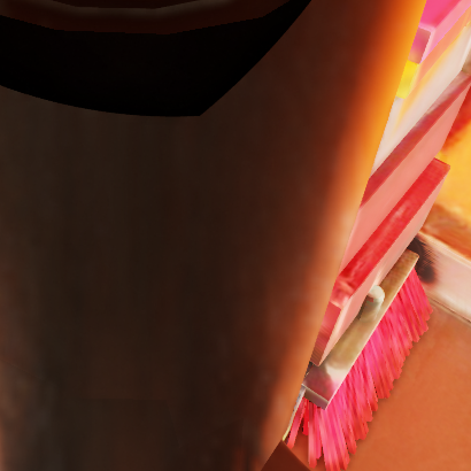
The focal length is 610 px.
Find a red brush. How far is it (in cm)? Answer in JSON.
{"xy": [346, 363], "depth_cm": 67.5}
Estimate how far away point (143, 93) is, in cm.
2.1
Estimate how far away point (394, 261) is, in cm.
75.1
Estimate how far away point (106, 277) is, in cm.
2.3
